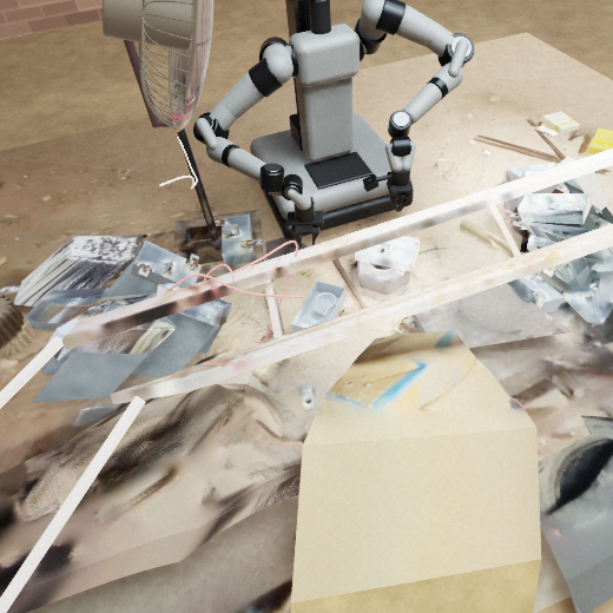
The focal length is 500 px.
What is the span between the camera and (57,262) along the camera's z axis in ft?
5.141

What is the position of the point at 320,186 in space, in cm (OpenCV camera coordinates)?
(4.5, -39.8, 164.0)

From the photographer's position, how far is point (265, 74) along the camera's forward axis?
1340 millimetres

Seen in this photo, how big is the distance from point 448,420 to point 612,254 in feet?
2.834

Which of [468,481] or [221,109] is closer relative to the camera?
[468,481]

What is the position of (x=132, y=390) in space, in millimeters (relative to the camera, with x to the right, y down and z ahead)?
(-345, 167, 1007)

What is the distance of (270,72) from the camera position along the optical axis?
4.382 ft

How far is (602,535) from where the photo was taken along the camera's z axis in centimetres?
101.1

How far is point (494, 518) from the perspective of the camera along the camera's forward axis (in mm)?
974

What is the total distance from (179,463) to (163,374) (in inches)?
14.57

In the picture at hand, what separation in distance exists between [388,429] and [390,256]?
67.8cm

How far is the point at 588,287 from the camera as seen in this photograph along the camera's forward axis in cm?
145.4

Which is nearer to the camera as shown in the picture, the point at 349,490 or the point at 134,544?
the point at 349,490

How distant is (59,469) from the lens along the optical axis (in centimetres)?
118.8

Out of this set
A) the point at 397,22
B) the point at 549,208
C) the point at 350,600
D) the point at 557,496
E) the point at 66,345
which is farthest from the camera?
the point at 549,208

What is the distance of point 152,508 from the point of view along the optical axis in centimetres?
107.2

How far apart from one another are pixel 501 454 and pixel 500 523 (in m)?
0.130
